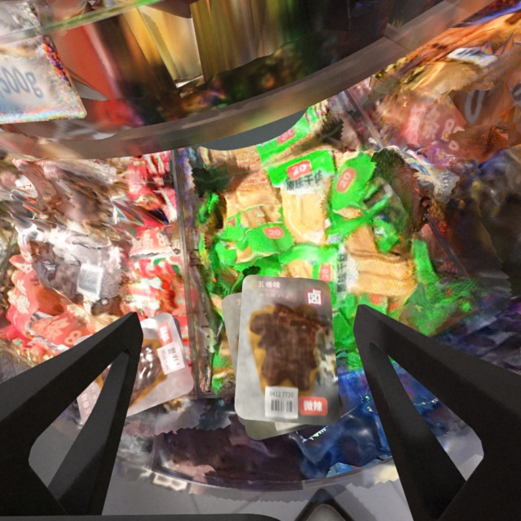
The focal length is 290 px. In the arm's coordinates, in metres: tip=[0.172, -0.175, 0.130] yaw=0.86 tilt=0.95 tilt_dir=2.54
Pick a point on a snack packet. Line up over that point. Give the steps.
Snack packet: at (281, 383)
Spot straight below the gripper: (271, 351)
Offset right in the picture ≈ 0.007 m
Offset up in the picture ≈ -0.023 m
Picture right, in the arm's axes = (cos(yaw), sin(yaw)) = (cos(0.86), sin(0.86)) = (0.652, 0.758)
Picture up, in the arm's axes = (-sin(yaw), cos(yaw)) = (-0.758, 0.652)
Move = offset right × picture right + offset up × picture up = 0.007 × (0.652, 0.758) + (-0.023) × (-0.758, 0.652) = (0.022, -0.010) m
Target = tip + move = (0.172, -0.175) + (0.022, -0.010) = (0.194, -0.185) m
Length of the move = √(0.022² + (-0.010)²) = 0.024 m
Already lined up (within 0.02 m)? 0.024 ≥ 0.02, so no
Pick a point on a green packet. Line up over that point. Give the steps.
Green packet: at (279, 241)
Spot straight below the gripper: (271, 351)
Offset right in the picture ≈ 0.015 m
Offset up in the picture ≈ 0.109 m
Picture right, in the arm's axes = (cos(yaw), sin(yaw)) = (cos(0.86), sin(0.86)) = (0.652, 0.758)
Picture up, in the arm's axes = (-sin(yaw), cos(yaw)) = (-0.758, 0.652)
Move = offset right × picture right + offset up × picture up = 0.015 × (0.652, 0.758) + 0.109 × (-0.758, 0.652) = (-0.073, 0.082) m
Target = tip + move = (0.172, -0.175) + (-0.073, 0.082) = (0.099, -0.093) m
Length of the move = √((-0.073)² + 0.082²) = 0.110 m
Already lined up (within 0.02 m)? 0.110 ≥ 0.02, so no
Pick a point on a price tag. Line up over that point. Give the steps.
Price tag: at (47, 87)
Spot straight below the gripper: (271, 351)
Offset right in the picture ≈ -0.088 m
Offset up in the picture ≈ 0.112 m
Picture right, in the arm's axes = (cos(yaw), sin(yaw)) = (cos(0.86), sin(0.86)) = (0.652, 0.758)
Picture up, in the arm's axes = (-sin(yaw), cos(yaw)) = (-0.758, 0.652)
Move = offset right × picture right + offset up × picture up = -0.088 × (0.652, 0.758) + 0.112 × (-0.758, 0.652) = (-0.142, 0.006) m
Target = tip + move = (0.172, -0.175) + (-0.142, 0.006) = (0.030, -0.169) m
Length of the move = √((-0.142)² + 0.006²) = 0.142 m
Already lined up (within 0.02 m)? 0.142 ≥ 0.02, so no
